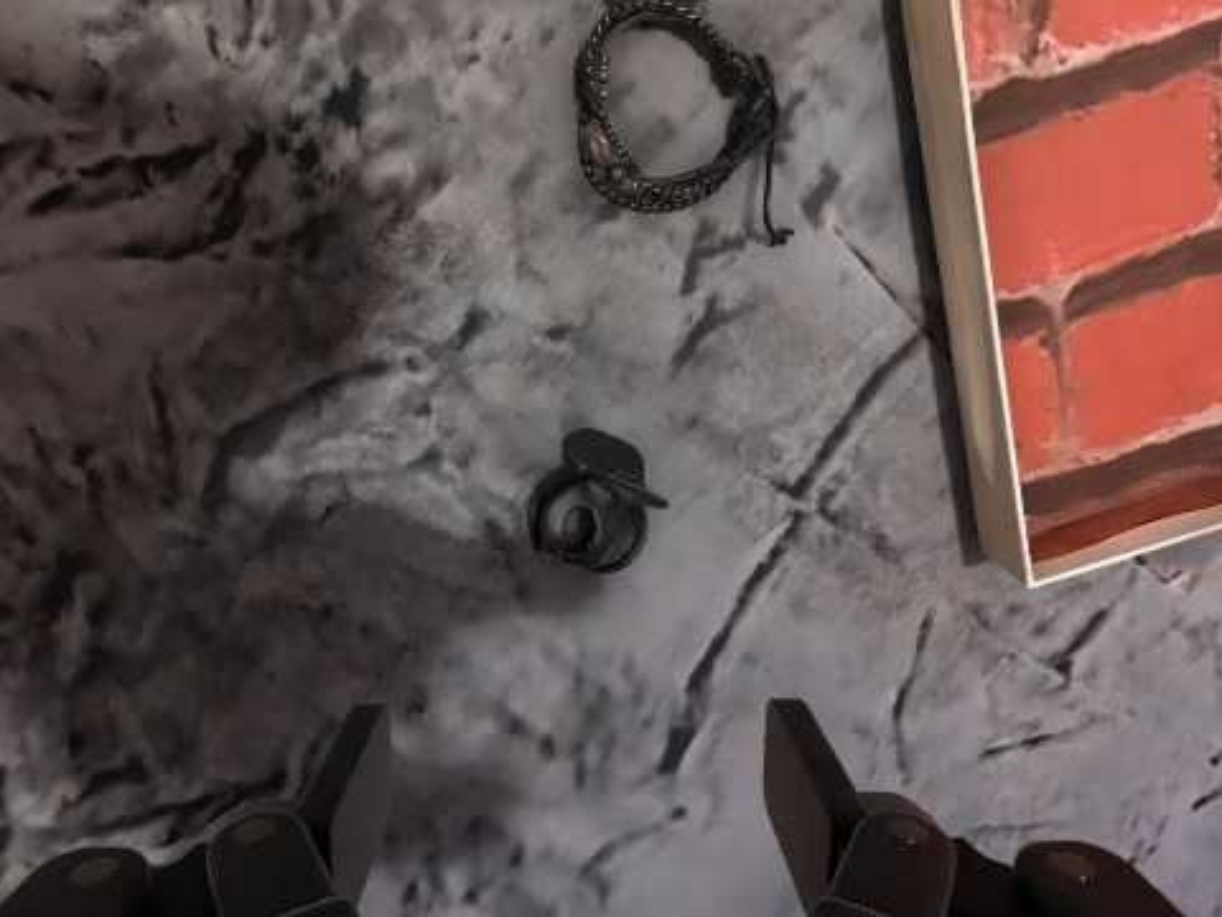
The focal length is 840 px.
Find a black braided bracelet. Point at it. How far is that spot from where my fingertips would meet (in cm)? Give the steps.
Where the fingertips would meet: at (577, 726), depth ~ 16.3 cm
Black braided bracelet: at (765, 100), depth ~ 29.0 cm
Forward = object depth - fingertip depth = 29.0 - 16.3 = 12.7 cm
Right of the fingertips ~ 6.6 cm
Down from the fingertips ~ -17.5 cm
Total distance = sqrt(forward**2 + right**2 + down**2) = sqrt(12.7**2 + 6.6**2 + (-17.5)**2) = 22.6 cm
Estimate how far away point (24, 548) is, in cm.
32.8
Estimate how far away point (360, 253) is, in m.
0.306
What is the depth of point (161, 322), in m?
0.311
